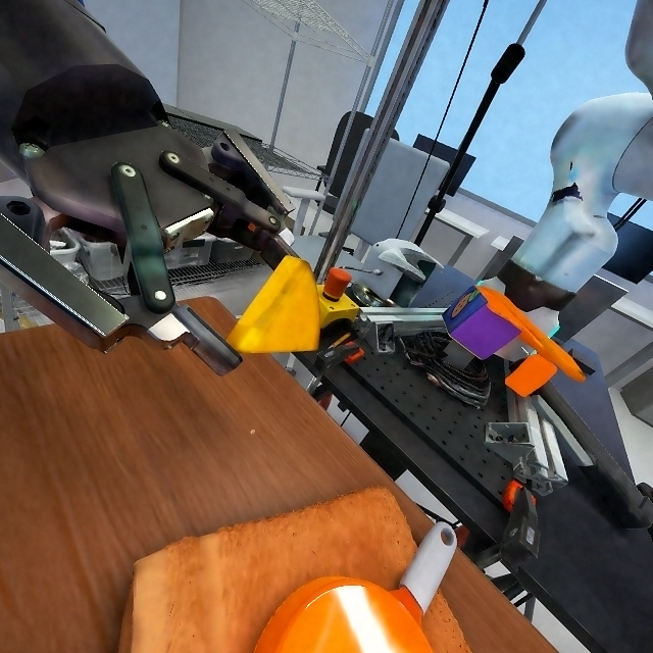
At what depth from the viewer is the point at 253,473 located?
21.0 cm

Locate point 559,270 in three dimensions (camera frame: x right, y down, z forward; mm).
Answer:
(352, -84, 418)

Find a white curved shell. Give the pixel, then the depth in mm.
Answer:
(388,262), 521 mm

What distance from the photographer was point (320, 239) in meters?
1.452

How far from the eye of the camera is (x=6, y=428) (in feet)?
0.586

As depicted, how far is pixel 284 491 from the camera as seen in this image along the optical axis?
20.8 centimetres

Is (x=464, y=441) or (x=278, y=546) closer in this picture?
(x=278, y=546)

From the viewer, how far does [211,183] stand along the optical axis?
0.478 ft

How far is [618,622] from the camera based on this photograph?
26.6 centimetres

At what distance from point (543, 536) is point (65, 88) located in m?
0.514

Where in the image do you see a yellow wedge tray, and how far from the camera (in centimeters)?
(287, 324), 15.4 centimeters

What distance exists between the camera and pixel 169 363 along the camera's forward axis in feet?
0.848

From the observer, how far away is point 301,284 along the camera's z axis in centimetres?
16.0

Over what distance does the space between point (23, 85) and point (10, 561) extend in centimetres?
21.2

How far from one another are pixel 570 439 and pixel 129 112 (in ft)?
1.860

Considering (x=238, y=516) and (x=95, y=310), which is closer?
(x=95, y=310)

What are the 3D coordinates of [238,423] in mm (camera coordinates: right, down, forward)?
(-75, 83, 236)

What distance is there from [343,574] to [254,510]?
2.70 inches

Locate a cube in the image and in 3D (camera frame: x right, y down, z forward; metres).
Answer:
[492, 333], at (0.238, 0.010, 0.398)

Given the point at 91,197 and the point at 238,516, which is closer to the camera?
the point at 91,197
